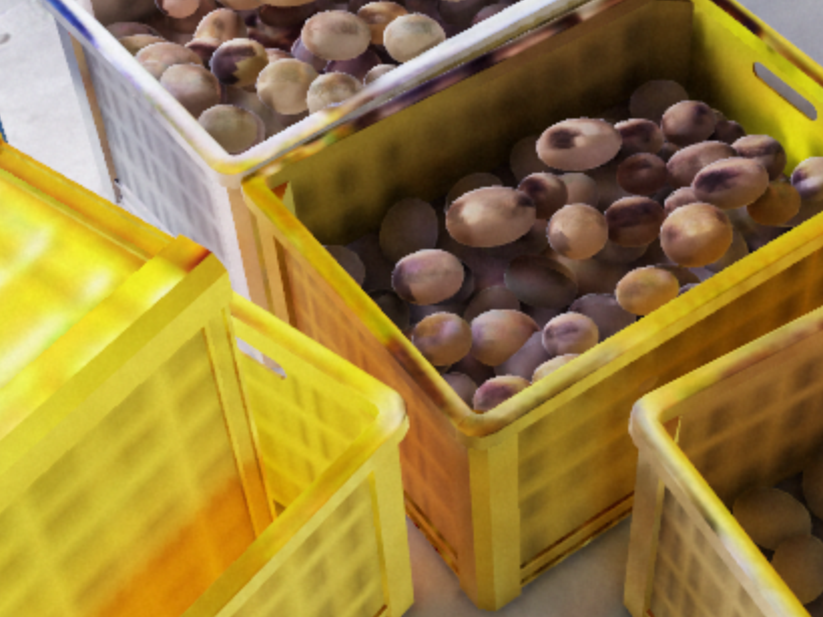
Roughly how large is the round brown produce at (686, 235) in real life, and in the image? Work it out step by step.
Actual span ≈ 6.0 cm
Opposite edges: (660, 235), (732, 235)
Span in pixels = 732 - 660 = 72 px
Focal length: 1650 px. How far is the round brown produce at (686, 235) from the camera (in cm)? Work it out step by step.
Distance from the camera = focal length · actual span / span in pixels = 1650 · 6.0 / 72 = 137.5 cm
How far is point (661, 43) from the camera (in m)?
1.618
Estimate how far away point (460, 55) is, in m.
1.492
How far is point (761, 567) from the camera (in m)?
1.149
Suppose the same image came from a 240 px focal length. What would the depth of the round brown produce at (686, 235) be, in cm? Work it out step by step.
Distance from the camera = focal length · actual span / span in pixels = 240 · 6.0 / 72 = 20.0 cm
